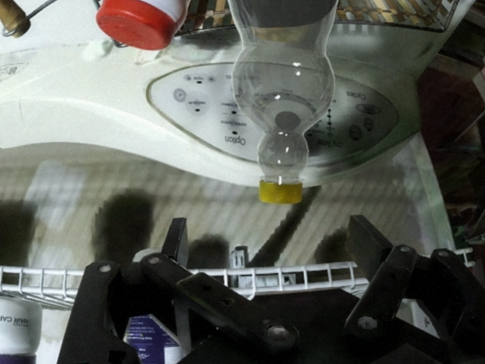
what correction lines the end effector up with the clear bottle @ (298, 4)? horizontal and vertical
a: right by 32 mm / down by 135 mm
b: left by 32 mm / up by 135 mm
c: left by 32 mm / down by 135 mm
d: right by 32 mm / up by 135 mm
d
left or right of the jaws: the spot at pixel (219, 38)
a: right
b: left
b
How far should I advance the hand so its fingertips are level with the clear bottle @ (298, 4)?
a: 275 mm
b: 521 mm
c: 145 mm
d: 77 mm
d
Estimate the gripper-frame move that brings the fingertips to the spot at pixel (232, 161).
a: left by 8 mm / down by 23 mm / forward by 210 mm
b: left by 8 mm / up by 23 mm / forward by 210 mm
a
